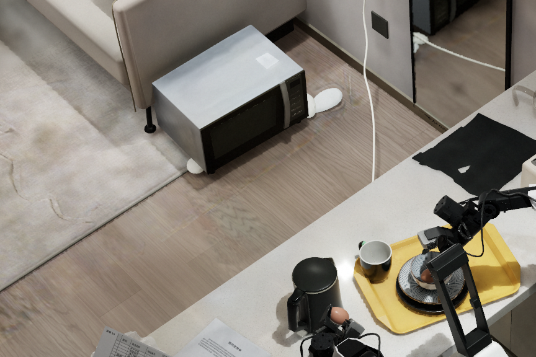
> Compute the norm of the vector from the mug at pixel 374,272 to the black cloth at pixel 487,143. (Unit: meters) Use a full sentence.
distance from the mug at pixel 374,272 to the black cloth at pixel 487,143 is roughly 0.64 m
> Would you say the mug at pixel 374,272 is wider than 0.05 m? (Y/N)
Y
